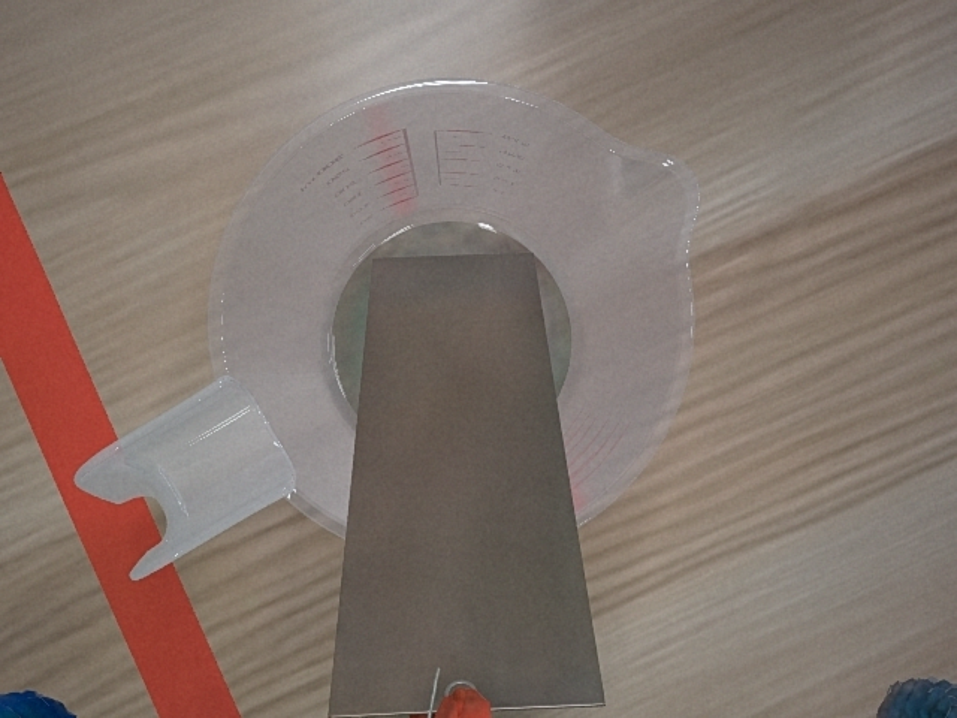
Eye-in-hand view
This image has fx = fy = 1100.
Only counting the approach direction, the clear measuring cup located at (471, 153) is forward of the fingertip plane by 15 centimetres.
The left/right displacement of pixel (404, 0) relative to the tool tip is 2 centimetres left.
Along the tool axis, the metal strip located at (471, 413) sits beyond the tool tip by 10 centimetres.
